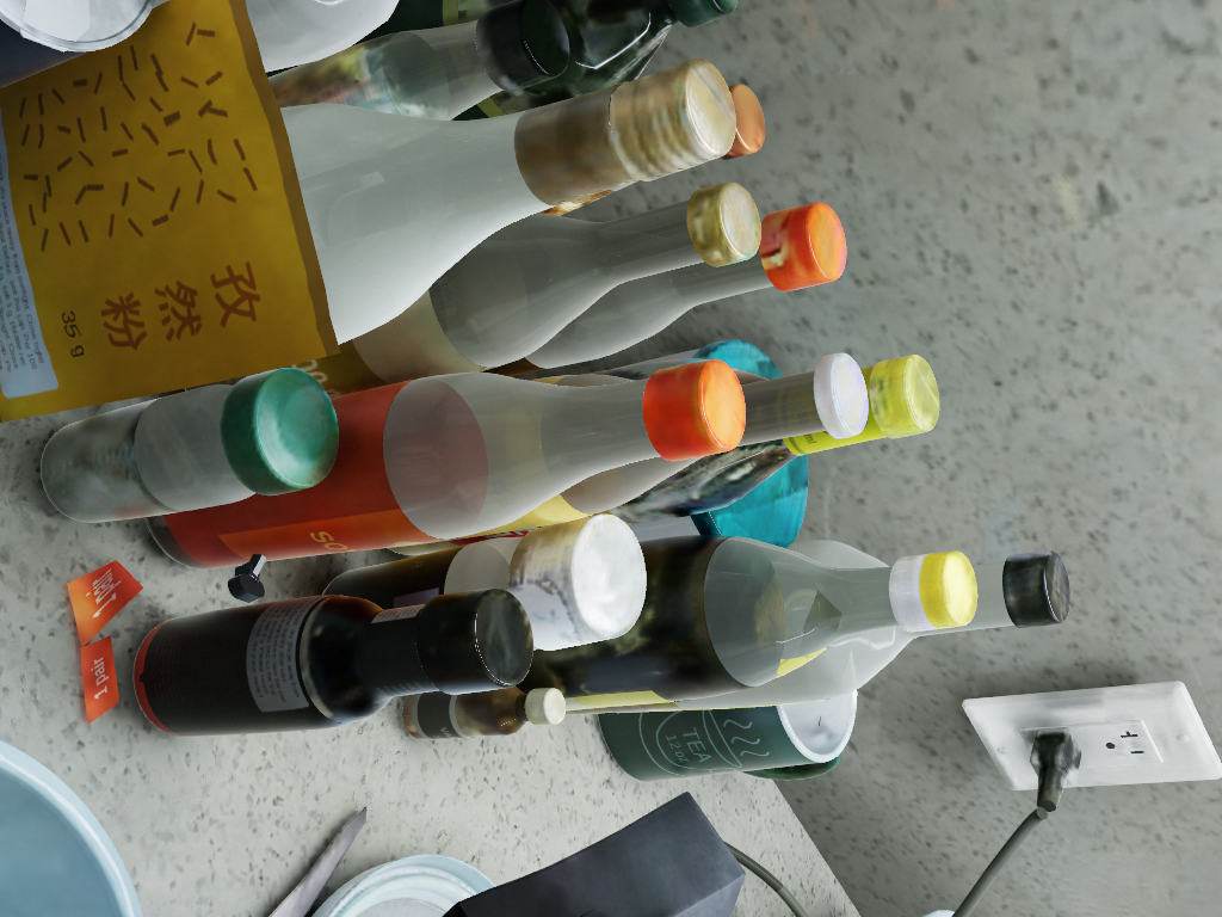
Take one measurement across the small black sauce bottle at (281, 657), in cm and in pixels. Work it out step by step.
Physical span ≈ 4.7 cm
Opposite edges: (273, 601), (292, 731)
Apparent span = √((292 − 273)² + (731 − 601)²) = 131 px
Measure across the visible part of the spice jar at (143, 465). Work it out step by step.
Physical span ≈ 4.0 cm
Opposite edges: (132, 406), (154, 515)
Apparent span = √((154 − 132)² + (515 − 406)²) = 111 px
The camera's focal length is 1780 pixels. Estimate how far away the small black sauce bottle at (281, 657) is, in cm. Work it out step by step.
Distance from the camera = focal length × physical span ÷ apparent span = 1780 × 4.7 ÷ 131 = 63.9 cm
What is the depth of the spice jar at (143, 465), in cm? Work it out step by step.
Distance from the camera = focal length × physical span ÷ apparent span = 1780 × 4.0 ÷ 111 = 64.1 cm
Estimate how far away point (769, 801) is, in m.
1.044
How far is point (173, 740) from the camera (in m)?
0.682
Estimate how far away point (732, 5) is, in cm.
65.7
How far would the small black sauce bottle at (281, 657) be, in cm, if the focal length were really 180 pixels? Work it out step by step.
Distance from the camera = focal length × physical span ÷ apparent span = 180 × 4.7 ÷ 131 = 6.5 cm
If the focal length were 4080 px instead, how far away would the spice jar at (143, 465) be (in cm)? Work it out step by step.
Distance from the camera = focal length × physical span ÷ apparent span = 4080 × 4.0 ÷ 111 = 147.0 cm
